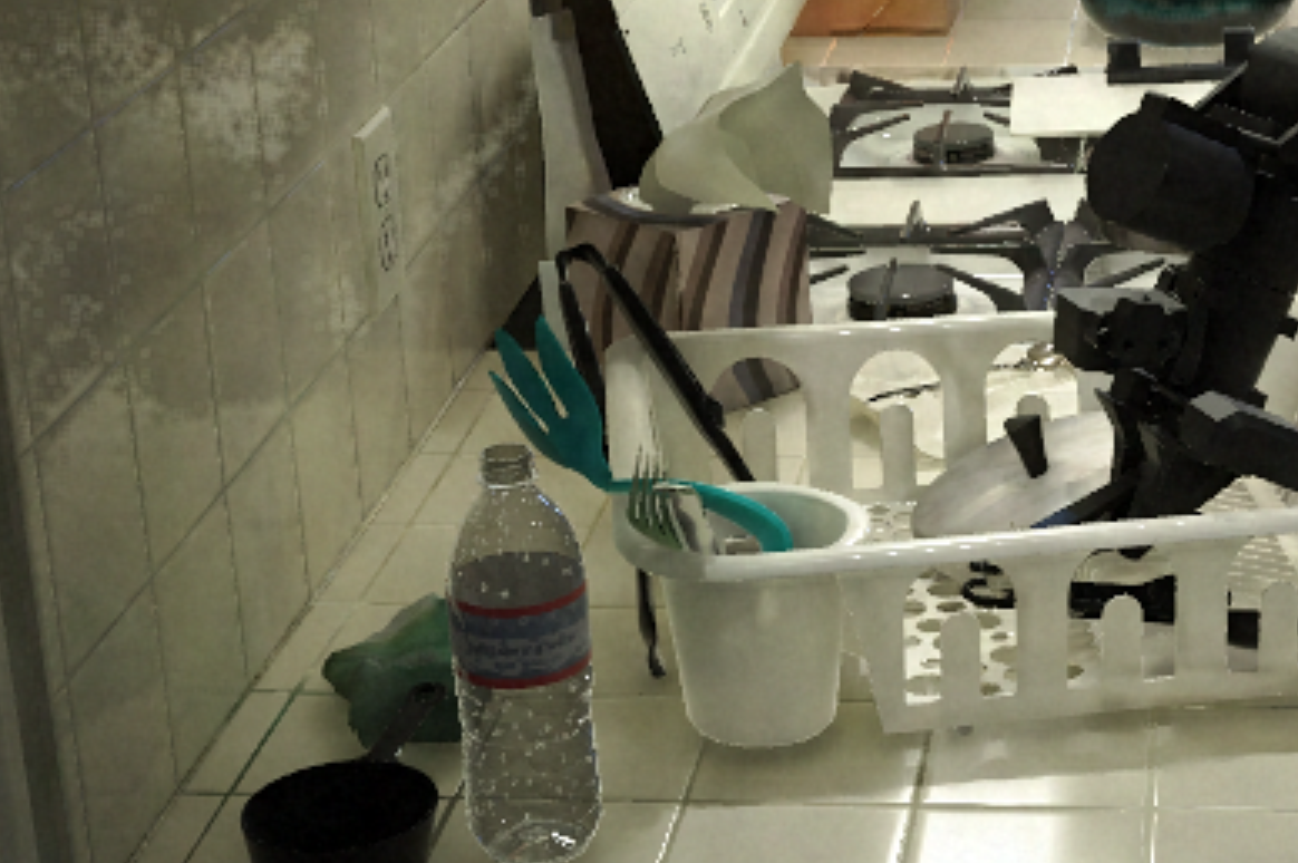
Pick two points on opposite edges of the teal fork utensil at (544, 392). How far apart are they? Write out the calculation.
Actual size ≈ 9.5 cm
Edge pixels: (505, 331), (608, 494)
Apparent size = √((608 - 505)² + (494 - 331)²) = 193 px
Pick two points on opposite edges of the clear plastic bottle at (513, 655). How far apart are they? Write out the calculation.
Actual size ≈ 6.2 cm
Edge pixels: (451, 660), (591, 650)
Apparent size = √((591 - 451)² + (660 - 650)²) = 140 px
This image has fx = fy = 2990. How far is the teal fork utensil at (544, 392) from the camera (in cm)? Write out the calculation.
Distance = focal length · actual size / apparent size = 2990 · 9.5 / 193 = 147.2 cm
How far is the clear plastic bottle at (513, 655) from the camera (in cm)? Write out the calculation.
Distance = focal length · actual size / apparent size = 2990 · 6.2 / 140 = 132.4 cm
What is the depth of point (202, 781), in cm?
145.8
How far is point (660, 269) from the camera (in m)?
1.87
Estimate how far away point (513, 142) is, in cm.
212.5
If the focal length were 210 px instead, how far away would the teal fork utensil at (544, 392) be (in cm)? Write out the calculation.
Distance = focal length · actual size / apparent size = 210 · 9.5 / 193 = 10.3 cm
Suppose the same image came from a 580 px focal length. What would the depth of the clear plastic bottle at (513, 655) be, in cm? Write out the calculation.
Distance = focal length · actual size / apparent size = 580 · 6.2 / 140 = 25.7 cm
